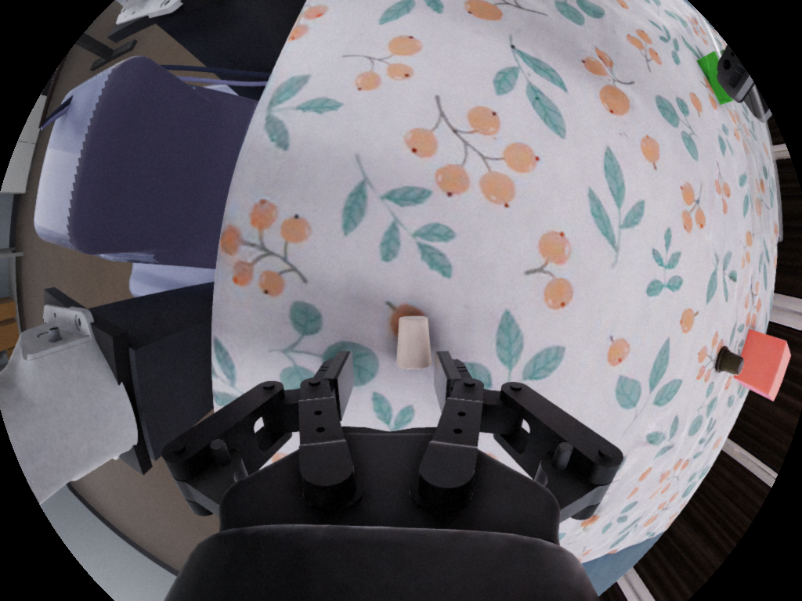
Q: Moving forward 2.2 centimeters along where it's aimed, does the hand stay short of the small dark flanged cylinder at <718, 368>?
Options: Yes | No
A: No
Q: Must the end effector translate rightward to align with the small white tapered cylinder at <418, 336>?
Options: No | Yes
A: Yes
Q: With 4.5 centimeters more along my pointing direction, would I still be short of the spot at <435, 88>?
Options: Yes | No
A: No
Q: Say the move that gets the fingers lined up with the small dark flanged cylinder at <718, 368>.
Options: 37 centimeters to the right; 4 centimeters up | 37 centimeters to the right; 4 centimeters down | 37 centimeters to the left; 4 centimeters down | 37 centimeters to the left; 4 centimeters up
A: 37 centimeters to the right; 4 centimeters down
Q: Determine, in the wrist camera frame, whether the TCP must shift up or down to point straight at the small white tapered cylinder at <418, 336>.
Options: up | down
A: up
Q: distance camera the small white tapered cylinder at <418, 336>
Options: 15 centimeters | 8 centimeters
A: 15 centimeters
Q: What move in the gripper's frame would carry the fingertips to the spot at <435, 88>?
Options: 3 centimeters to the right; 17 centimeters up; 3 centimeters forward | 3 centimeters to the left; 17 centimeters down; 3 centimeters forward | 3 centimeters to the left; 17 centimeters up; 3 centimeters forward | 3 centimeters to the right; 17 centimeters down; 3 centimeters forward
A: 3 centimeters to the right; 17 centimeters up; 3 centimeters forward
